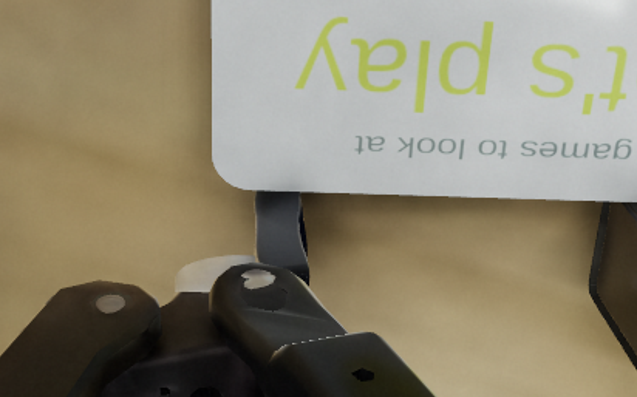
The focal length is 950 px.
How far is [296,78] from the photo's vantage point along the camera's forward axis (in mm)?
147

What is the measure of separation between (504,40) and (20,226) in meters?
0.09

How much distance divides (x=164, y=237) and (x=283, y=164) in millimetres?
31

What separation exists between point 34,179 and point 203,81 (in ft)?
0.12

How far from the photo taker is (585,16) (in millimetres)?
144

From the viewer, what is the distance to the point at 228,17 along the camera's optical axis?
0.14 meters

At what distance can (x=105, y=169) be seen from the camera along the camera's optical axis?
16.6cm

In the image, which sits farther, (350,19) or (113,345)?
(350,19)

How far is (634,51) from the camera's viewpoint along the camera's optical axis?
0.15 m

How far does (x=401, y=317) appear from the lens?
178 mm

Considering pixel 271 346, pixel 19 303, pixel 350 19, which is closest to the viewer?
pixel 271 346

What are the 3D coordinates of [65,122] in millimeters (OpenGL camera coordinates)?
(-44, 13, -162)

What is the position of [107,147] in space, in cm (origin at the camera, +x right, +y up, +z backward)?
(-3.7, 0.9, -16.4)

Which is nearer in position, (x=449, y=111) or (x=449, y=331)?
(x=449, y=111)

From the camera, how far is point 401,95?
0.487 feet

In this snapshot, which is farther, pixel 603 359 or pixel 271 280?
pixel 603 359

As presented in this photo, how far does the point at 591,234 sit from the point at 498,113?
3.7cm

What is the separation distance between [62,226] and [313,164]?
0.05 meters

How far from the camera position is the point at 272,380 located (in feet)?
0.34

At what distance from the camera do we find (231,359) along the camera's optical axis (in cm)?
11.8

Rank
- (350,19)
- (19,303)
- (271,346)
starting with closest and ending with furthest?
(271,346) → (350,19) → (19,303)

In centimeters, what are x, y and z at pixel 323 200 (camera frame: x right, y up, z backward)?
(0.1, 0.0, -16.9)
